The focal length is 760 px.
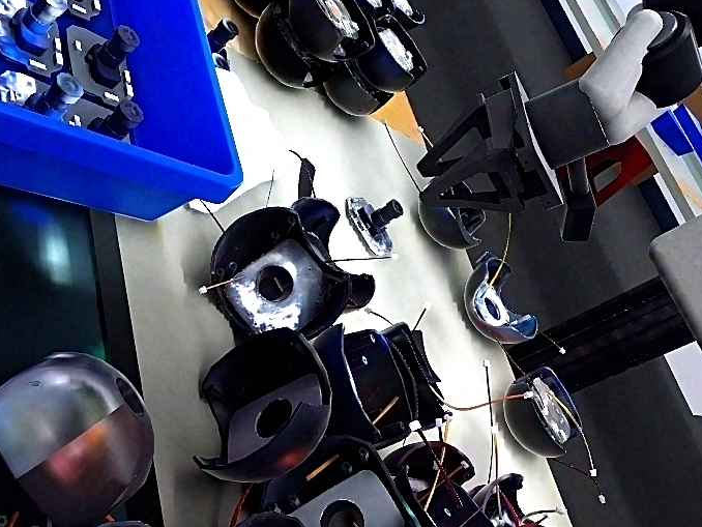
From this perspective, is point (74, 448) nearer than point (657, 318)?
Yes

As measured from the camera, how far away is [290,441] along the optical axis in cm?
35.8

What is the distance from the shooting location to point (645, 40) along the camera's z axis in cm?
55.0

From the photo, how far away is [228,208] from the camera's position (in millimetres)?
522

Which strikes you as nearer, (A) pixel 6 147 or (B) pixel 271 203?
(A) pixel 6 147

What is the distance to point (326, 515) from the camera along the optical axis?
1.375 ft

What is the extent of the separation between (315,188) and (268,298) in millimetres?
150

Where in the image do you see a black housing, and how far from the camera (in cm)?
[487, 321], 71.5 cm

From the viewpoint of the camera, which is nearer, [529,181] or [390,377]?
[390,377]

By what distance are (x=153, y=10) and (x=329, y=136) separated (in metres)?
0.233

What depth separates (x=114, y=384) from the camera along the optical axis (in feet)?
1.067

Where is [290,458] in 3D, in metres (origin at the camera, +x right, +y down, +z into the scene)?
(-0.029, 0.094, 0.364)

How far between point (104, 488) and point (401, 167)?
1.775ft

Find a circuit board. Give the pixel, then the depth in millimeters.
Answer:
(377, 238), 659 millimeters

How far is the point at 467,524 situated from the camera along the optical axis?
475mm

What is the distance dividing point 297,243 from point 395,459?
146 millimetres

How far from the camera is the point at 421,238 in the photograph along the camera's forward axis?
2.433ft

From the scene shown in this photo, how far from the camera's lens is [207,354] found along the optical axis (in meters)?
0.438

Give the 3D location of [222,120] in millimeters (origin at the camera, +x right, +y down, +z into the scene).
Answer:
(-75, -83, 440)
